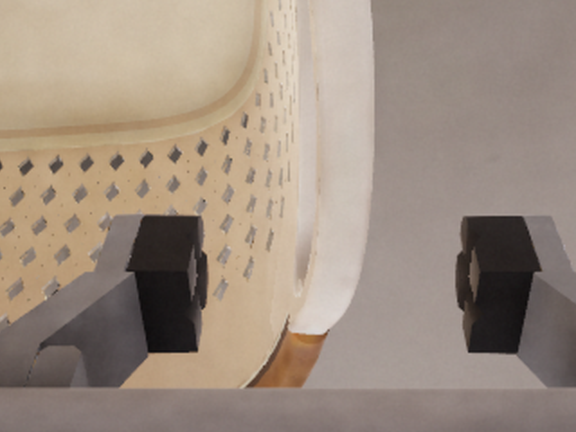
Is the surface at [281, 125] nearer to the point the photo was taken from than the surface at [276, 398]?
[A] No
[B] Yes
Answer: A
Tell me how far it is between the surface at [281, 204] and the surface at [161, 290].
[A] 38.5 cm
[B] 11.6 cm
[C] 21.1 cm
Answer: B
Looking at this photo, what's the depth of the surface at [144, 218]?
[A] 54.8 cm
[B] 34.5 cm
[C] 13.6 cm
[D] 21.7 cm
Answer: C
the depth at the surface at [24, 303]?
[A] 49.1 cm
[B] 27.7 cm
Answer: B
Estimate how far from the lens the surface at [281, 204] is.
[A] 11.5 cm
[B] 24.1 cm
Answer: B
How far away does the surface at [161, 290] sit from the point where this was shot?
[A] 27.1 cm
[B] 6.0 cm
[C] 57.4 cm
[D] 12.8 cm
Answer: D
Distance of the surface at [436, 49] from the lens?
[A] 31.4 cm
[B] 15.8 cm
Answer: A
